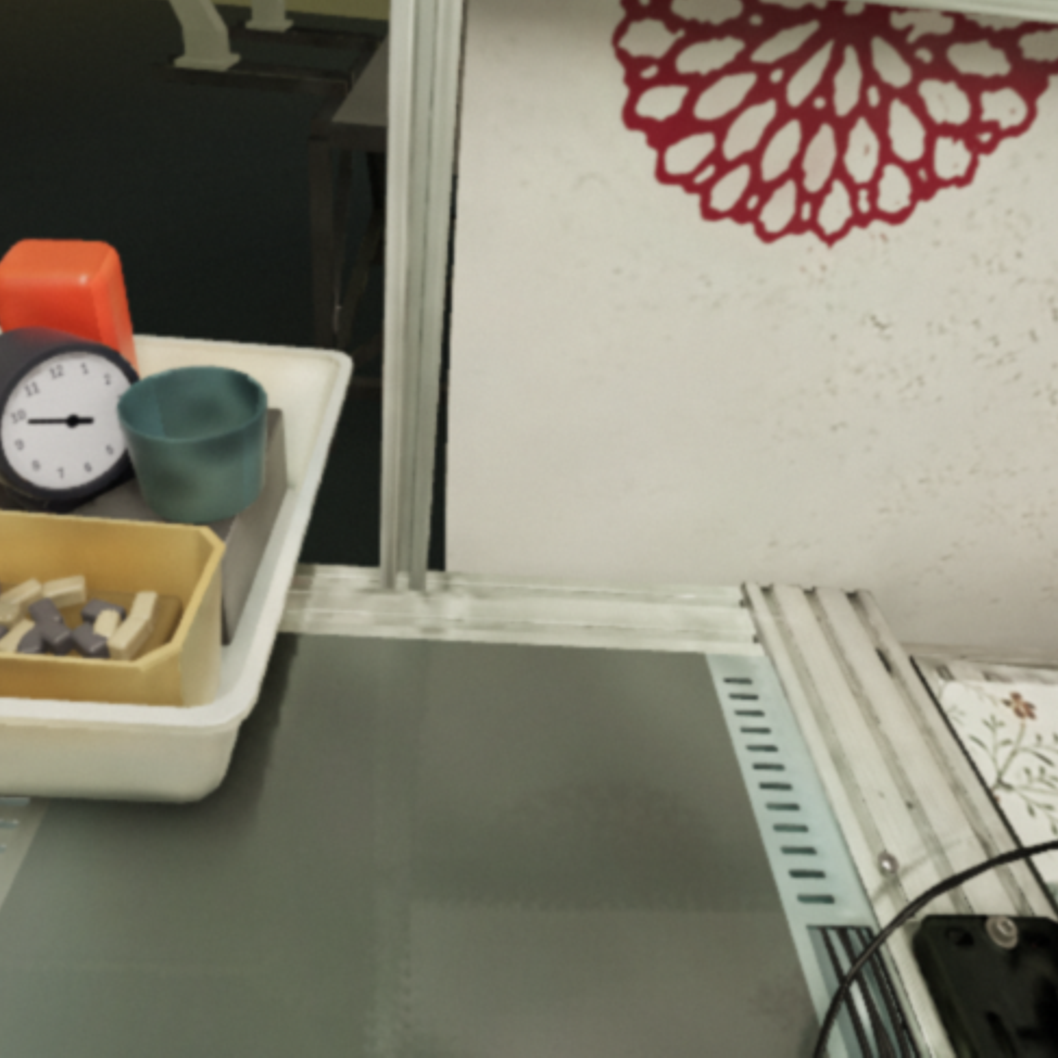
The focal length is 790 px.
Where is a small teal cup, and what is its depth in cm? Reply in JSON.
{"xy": [200, 444], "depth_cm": 38.8}
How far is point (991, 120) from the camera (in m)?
0.368
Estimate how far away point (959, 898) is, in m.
0.372
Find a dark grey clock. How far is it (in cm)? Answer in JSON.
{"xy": [53, 396], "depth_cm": 39.4}
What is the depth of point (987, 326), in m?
0.430
